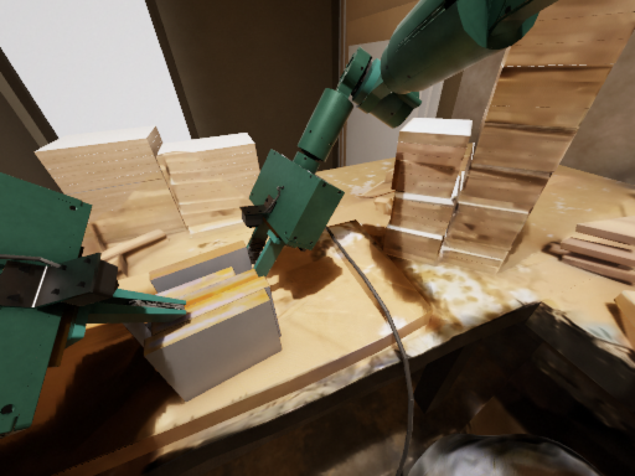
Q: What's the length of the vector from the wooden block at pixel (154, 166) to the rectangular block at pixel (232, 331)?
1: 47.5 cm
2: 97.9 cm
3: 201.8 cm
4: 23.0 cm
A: 1
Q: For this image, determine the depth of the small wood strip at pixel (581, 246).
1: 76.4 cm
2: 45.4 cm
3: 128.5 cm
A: 2
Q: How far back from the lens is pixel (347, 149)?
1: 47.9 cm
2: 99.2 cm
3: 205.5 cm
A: 3
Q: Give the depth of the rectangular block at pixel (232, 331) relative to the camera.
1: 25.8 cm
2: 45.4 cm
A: 1
